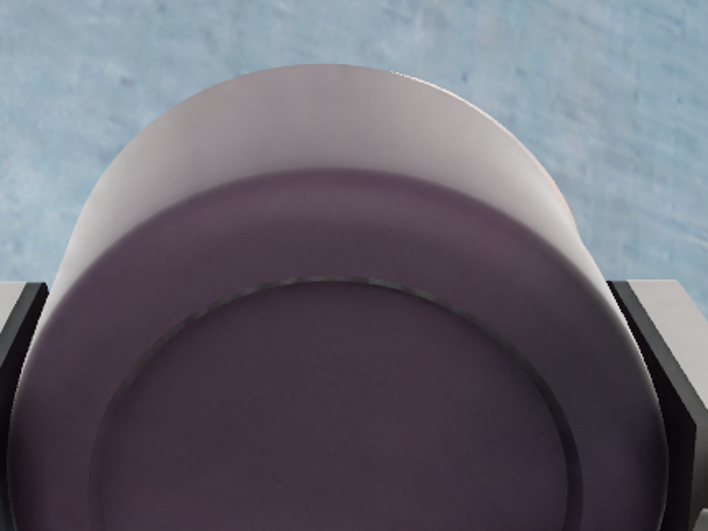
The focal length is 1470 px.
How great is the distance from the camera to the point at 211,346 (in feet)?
0.397

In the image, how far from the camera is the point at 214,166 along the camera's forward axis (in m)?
0.124

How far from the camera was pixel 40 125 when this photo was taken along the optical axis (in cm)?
30.0

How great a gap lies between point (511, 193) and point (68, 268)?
0.040 metres

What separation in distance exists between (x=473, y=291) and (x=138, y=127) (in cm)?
20.3

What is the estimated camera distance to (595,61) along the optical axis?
38.1 cm

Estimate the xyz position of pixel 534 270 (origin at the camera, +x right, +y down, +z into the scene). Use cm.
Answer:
(1.4, 0.0, 12.0)

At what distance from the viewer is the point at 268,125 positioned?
13.2 cm

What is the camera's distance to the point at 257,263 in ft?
0.385

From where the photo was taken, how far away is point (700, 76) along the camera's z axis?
1.299ft

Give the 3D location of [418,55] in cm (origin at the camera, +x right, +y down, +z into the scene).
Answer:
(1.5, -5.1, 35.5)

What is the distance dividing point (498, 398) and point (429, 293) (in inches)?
0.46

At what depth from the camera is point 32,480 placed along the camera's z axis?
124 millimetres

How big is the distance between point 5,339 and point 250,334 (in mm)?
27
